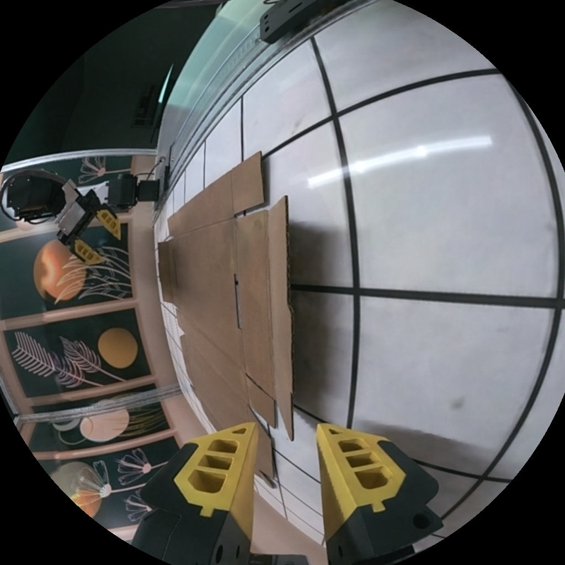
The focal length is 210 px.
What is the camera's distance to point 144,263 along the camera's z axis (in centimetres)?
72.8

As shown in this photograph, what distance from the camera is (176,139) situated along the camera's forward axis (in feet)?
1.196

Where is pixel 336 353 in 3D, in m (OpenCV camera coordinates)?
(0.032, 0.042, 0.115)

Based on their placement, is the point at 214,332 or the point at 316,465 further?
the point at 214,332

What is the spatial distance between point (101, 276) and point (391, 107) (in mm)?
938

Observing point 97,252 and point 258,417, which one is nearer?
point 258,417

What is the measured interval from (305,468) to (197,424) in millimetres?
654

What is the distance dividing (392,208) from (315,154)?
5.8 cm

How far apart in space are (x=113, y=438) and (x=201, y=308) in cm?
74.1

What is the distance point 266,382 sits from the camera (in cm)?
17.0

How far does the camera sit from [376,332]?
0.095 m

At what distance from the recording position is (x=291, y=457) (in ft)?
0.560

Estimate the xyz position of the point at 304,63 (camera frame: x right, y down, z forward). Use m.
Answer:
(0.017, -0.162, 0.093)

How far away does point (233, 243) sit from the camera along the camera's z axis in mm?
184

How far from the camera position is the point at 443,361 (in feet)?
0.223

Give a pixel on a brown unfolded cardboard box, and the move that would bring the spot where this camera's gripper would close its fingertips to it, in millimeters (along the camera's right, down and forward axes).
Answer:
(204, 238), offset (-98, -130, 150)

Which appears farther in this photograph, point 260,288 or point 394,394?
point 260,288

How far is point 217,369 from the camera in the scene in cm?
27.6
